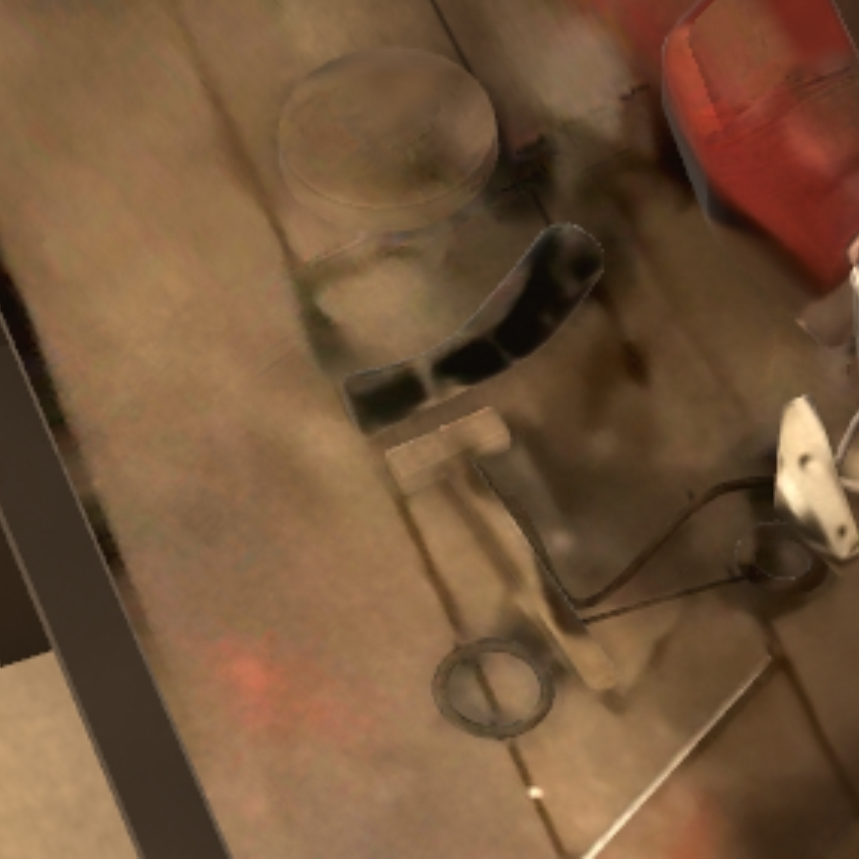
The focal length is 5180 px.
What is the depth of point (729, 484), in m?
2.715
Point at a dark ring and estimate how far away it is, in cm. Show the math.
Location: (441, 672)
Edge pixels: (440, 662), (545, 714)
Span in pixels = √((545 - 440)² + (714 - 662)²) = 117 px
Actual span ≈ 6.3 cm
Distance from the camera = focal length · actual span / span in pixels = 5180 · 6.3 / 117 = 278.9 cm
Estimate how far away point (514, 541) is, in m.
2.688
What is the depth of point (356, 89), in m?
2.862
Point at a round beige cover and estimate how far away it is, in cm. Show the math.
Location: (380, 153)
Edge pixels: (280, 139), (497, 139)
Span in pixels = 497 - 280 = 217 px
Actual span ≈ 12.0 cm
Distance from the camera = focal length · actual span / span in pixels = 5180 · 12.0 / 217 = 286.5 cm
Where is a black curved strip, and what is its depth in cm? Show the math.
Location: (429, 383)
Edge pixels: (355, 429), (600, 246)
Span in pixels = √((600 - 355)² + (429 - 246)²) = 306 px
Actual span ≈ 17.2 cm
Distance from the camera = focal length · actual span / span in pixels = 5180 · 17.2 / 306 = 291.2 cm
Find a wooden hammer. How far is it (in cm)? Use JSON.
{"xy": [417, 465], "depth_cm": 272.0}
